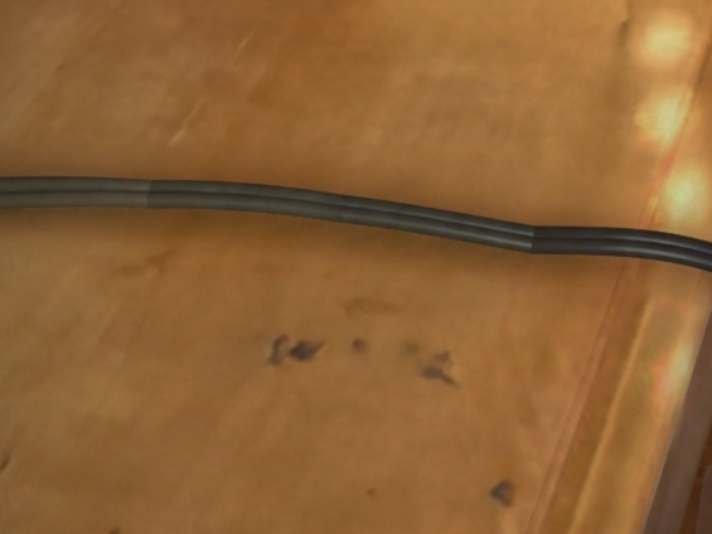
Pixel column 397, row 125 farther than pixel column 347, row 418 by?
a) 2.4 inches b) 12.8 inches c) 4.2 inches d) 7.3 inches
a)
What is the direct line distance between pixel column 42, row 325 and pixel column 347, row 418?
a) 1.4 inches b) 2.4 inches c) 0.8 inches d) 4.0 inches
b)
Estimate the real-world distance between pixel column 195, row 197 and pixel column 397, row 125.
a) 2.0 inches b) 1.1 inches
a)
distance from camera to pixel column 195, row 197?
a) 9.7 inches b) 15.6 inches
b)
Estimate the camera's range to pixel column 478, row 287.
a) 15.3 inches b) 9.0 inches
a)
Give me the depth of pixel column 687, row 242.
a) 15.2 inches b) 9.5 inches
a)
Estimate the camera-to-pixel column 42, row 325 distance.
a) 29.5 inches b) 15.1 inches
b)
